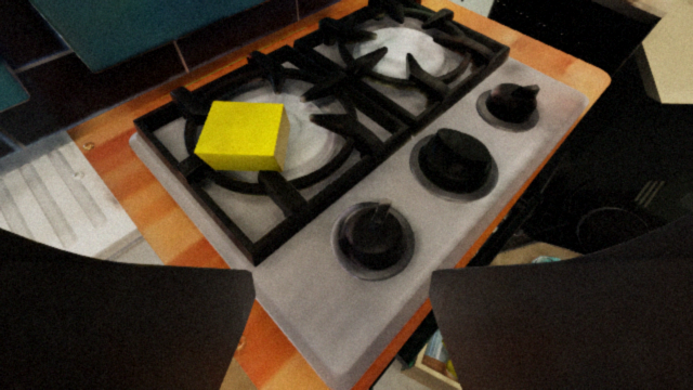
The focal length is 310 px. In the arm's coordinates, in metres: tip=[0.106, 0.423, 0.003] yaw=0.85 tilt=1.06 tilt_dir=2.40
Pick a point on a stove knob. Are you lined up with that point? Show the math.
Stove knob: at (374, 233)
Where the gripper would land if it went straight down: (339, 318)
Gap right in the image ≈ 0.018 m
Gap up in the image ≈ 0.040 m
Image right, in the arm's axes = (cos(yaw), sin(yaw)) = (cos(0.85), sin(0.85)) = (0.660, 0.751)
Image up, in the arm's axes = (-sin(yaw), cos(yaw)) = (-0.751, 0.660)
Move = gap right * image right + gap up * image up = 0.018 * (0.660, 0.751) + 0.040 * (-0.751, 0.660) = (-0.018, 0.040) m
Goal = tip + move = (0.106, 0.423) + (-0.018, 0.040) = (0.088, 0.463) m
Length of the move = sqrt((-0.018)^2 + 0.040^2) = 0.044 m
Lined up (within 0.02 m)? 0.044 >= 0.02, so no
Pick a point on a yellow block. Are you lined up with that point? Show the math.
Yellow block: at (256, 145)
Where the gripper would land if it went straight down: (339, 318)
Gap right in the image ≈ -0.044 m
Gap up in the image ≈ 0.074 m
Image right, in the arm's axes = (cos(yaw), sin(yaw)) = (cos(0.85), sin(0.85)) = (0.660, 0.751)
Image up, in the arm's axes = (-sin(yaw), cos(yaw)) = (-0.751, 0.660)
Move = gap right * image right + gap up * image up = -0.044 * (0.660, 0.751) + 0.074 * (-0.751, 0.660) = (-0.085, 0.016) m
Goal = tip + move = (0.106, 0.423) + (-0.085, 0.016) = (0.021, 0.439) m
Length of the move = sqrt((-0.085)^2 + 0.016^2) = 0.086 m
Lined up (within 0.02 m)? 0.086 >= 0.02, so no
